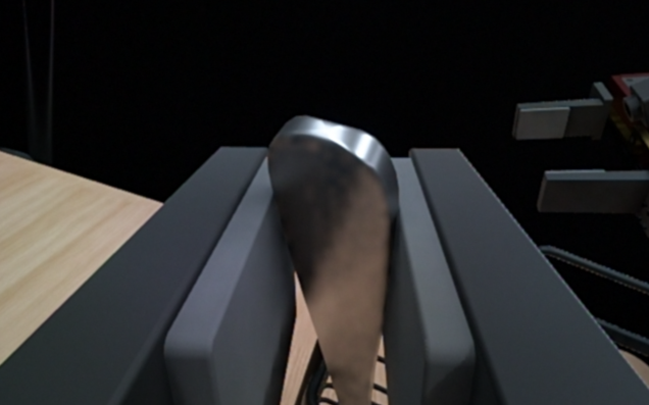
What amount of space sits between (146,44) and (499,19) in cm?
77.0

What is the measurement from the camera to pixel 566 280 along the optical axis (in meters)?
1.170

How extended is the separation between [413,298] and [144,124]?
1.197 m

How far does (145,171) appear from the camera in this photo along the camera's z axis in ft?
3.919

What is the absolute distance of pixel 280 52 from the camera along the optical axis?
1.011 meters

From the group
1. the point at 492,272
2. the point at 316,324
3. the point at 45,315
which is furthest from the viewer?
the point at 45,315

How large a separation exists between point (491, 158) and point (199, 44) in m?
0.726

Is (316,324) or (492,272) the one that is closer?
(492,272)

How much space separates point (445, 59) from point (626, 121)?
0.678 m

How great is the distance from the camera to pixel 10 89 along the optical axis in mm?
1216

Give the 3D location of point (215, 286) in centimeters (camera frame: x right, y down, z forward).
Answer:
(-0.8, 0.6, 3.3)

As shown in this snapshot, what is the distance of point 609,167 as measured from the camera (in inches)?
40.94

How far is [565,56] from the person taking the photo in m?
0.933

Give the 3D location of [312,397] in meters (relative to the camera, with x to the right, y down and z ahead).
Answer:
(-0.002, 0.039, 0.091)

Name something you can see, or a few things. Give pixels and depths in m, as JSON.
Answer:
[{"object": "black wire cutlery basket", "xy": [628, 338], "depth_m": 0.145}]

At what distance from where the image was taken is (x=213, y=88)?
3.534ft

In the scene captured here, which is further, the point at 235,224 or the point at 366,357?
the point at 366,357

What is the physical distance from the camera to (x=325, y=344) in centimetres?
7.8
